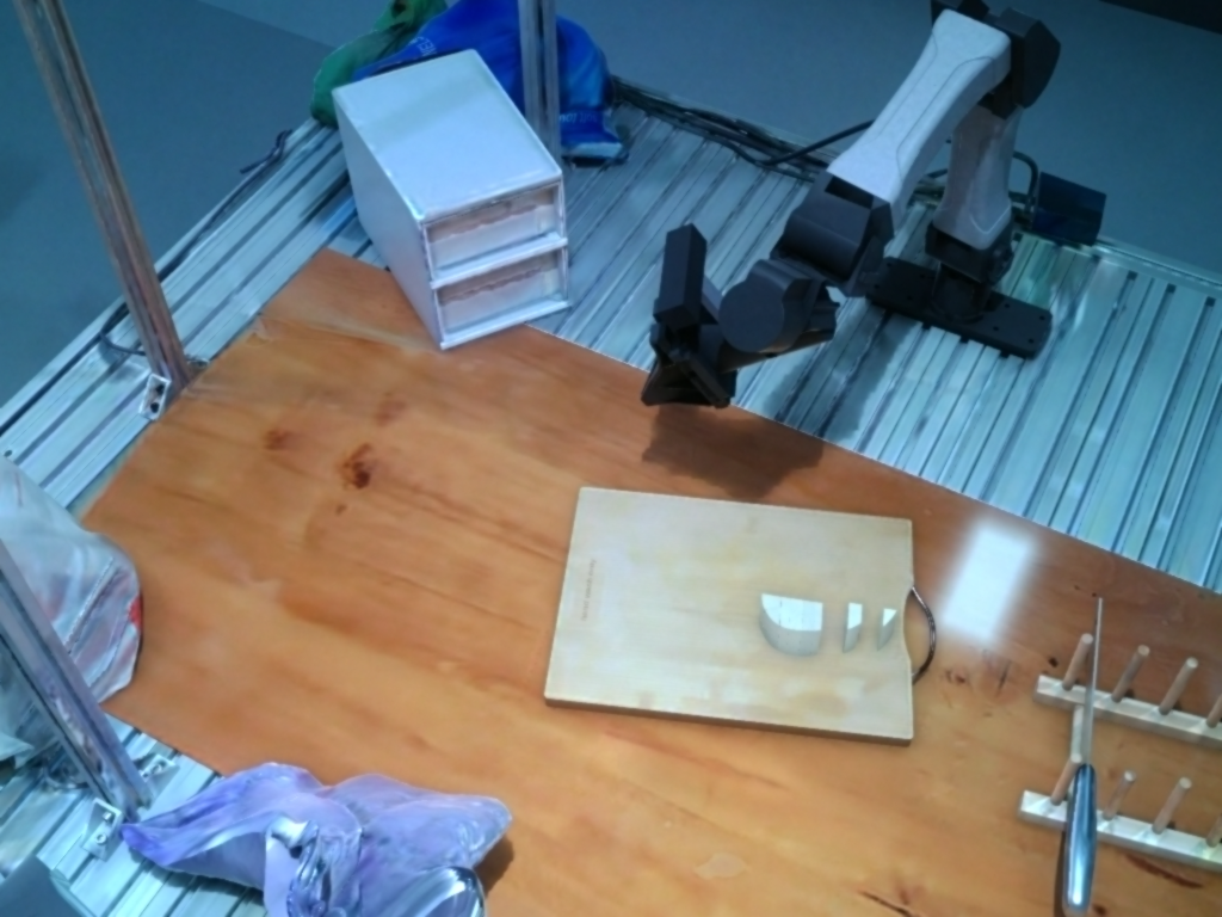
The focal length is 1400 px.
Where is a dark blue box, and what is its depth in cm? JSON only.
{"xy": [1061, 203], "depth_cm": 164.1}
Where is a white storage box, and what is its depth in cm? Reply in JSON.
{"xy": [429, 184], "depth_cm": 141.8}
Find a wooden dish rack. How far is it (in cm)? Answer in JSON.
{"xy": [1202, 855], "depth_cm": 115.6}
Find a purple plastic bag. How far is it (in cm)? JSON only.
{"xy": [352, 824], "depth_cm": 106.3}
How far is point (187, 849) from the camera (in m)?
1.103
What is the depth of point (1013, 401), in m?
1.496
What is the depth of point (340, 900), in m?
1.041
